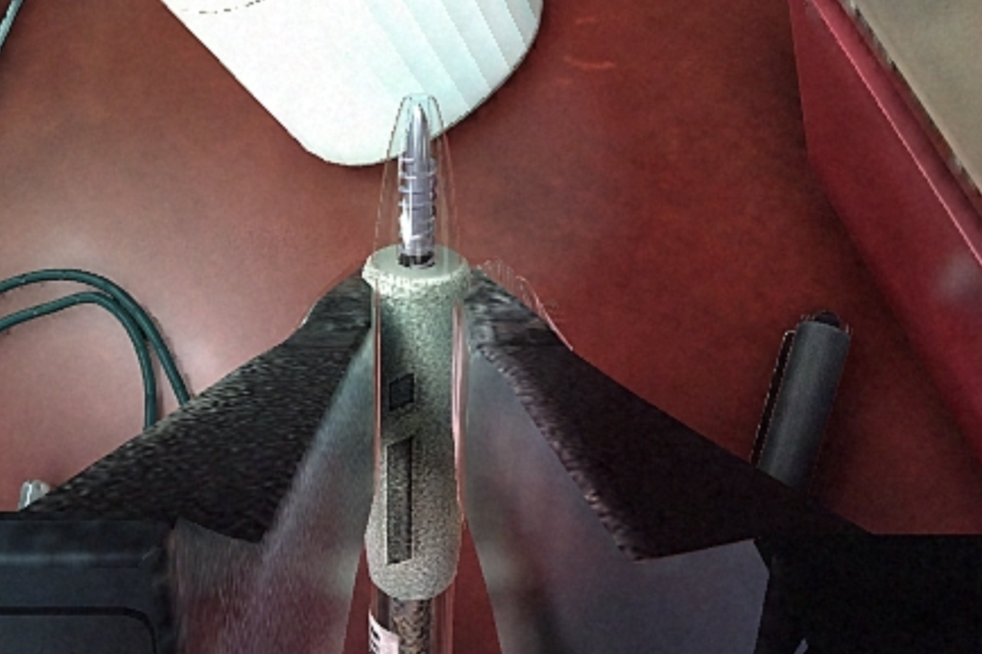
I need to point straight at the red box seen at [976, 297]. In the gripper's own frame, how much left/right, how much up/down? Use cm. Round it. The gripper should go 9 cm to the right and 2 cm down.
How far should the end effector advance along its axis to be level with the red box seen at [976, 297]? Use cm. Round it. It's 4 cm.
